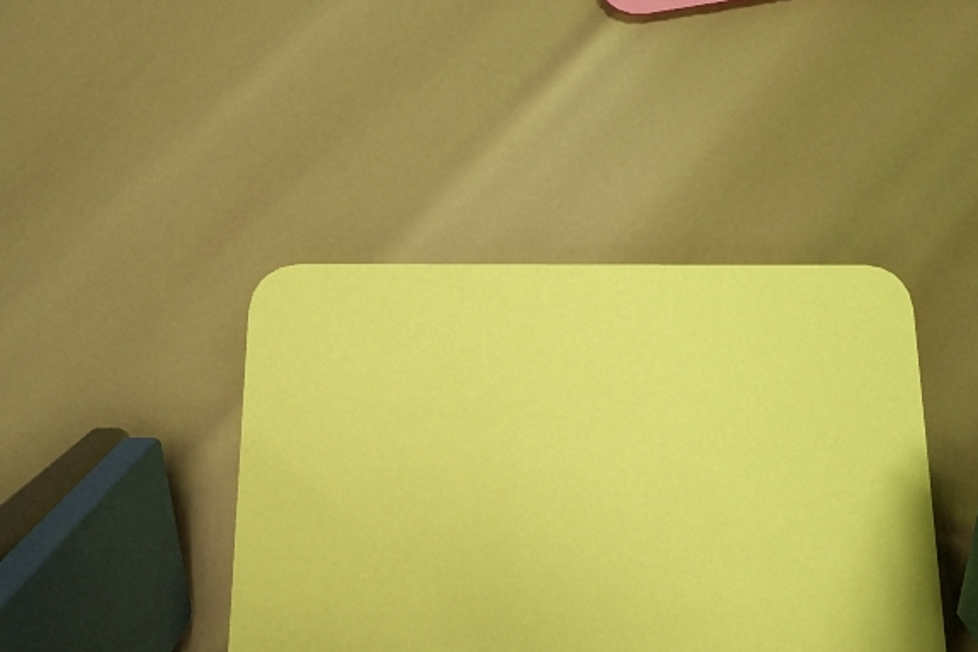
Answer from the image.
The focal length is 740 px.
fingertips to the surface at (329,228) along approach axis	2.0 centimetres
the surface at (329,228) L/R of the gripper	left
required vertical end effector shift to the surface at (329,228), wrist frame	up by 2.5 centimetres
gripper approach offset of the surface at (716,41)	3.5 centimetres
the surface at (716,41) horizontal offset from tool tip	right by 1.9 centimetres
